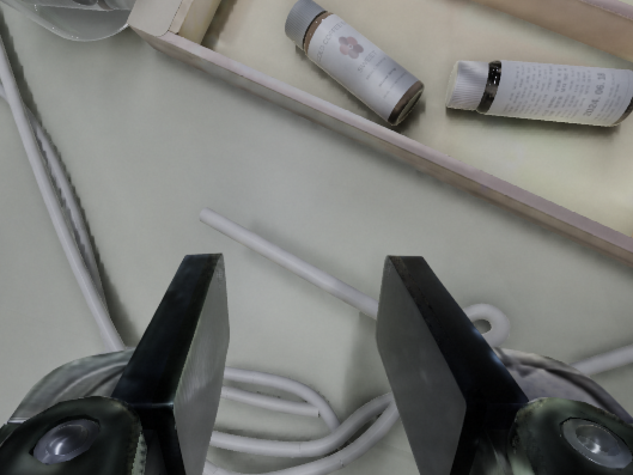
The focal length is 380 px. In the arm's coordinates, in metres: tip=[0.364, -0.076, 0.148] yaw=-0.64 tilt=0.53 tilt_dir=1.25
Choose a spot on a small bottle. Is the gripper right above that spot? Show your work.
Small bottle: pixel (595, 87)
Going straight down, the gripper lands at: (330, 283)
Gap right in the picture ≈ 0.114 m
Gap up in the picture ≈ 0.085 m
Picture right, in the arm's axes = (cos(yaw), sin(yaw)) = (cos(-0.64), sin(-0.64)) = (0.802, -0.597)
Picture up, in the arm's axes = (-sin(yaw), cos(yaw)) = (0.597, 0.802)
Move = gap right * picture right + gap up * picture up = 0.114 * (0.802, -0.597) + 0.085 * (0.597, 0.802) = (0.142, 0.000) m
Goal = tip + move = (0.364, -0.076) + (0.142, 0.000) = (0.506, -0.076) m
Distance to move = sqrt(0.142^2 + 0.000^2) = 0.142 m
Lined up (within 0.02 m)? 0.142 >= 0.02, so no
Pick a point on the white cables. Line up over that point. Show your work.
White cables: pixel (47, 190)
Going straight down, the gripper lands at: (330, 283)
Gap right in the picture ≈ -0.172 m
Gap up in the picture ≈ 0.054 m
Picture right, in the arm's axes = (cos(yaw), sin(yaw)) = (cos(-0.64), sin(-0.64)) = (0.802, -0.597)
Picture up, in the arm's axes = (-sin(yaw), cos(yaw)) = (0.597, 0.802)
Move = gap right * picture right + gap up * picture up = -0.172 * (0.802, -0.597) + 0.054 * (0.597, 0.802) = (-0.106, 0.146) m
Goal = tip + move = (0.364, -0.076) + (-0.106, 0.146) = (0.258, 0.070) m
Distance to move = sqrt((-0.106)^2 + 0.146^2) = 0.180 m
Lined up already (within 0.02 m)? 0.180 >= 0.02, so no
